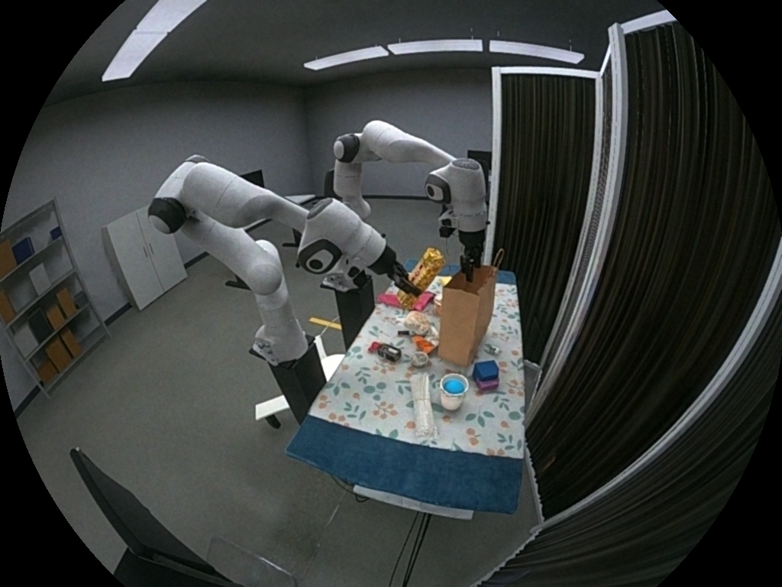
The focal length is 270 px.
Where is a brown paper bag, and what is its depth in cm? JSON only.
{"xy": [468, 300], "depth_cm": 71.9}
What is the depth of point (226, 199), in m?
0.462
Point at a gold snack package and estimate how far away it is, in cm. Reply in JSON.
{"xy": [431, 256], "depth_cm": 68.8}
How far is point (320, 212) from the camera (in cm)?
53.3
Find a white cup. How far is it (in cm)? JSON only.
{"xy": [447, 403], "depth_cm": 67.4}
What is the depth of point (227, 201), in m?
0.465
